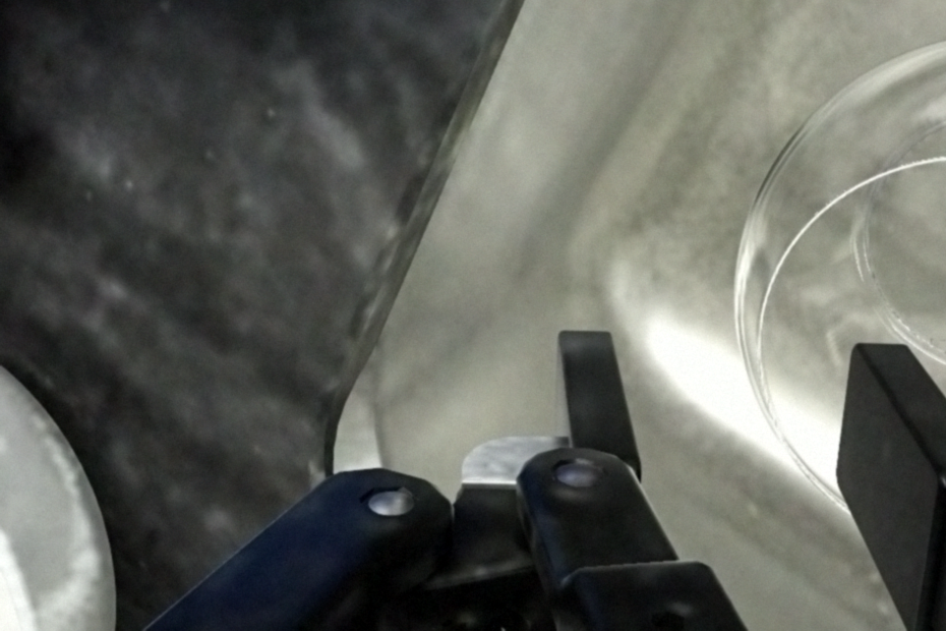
Find: distance between gripper tips and pixel [271, 110]. (Unit: millimetres) -> 127
Which way is pixel [405, 249], left or right of the gripper jaws? -> left
wrist cam: pixel [42, 408] above or below the jaws' center line, how far
(Unit: millimetres) -> down by 54
Compute the distance along the gripper's forward axis from the finger tips to pixel [405, 249]. (Unit: millimetres) -> 91
Is pixel [42, 408] beyond where the jaws end up after a 200 millimetres advance along their pointing direction? Answer yes or no. -> No
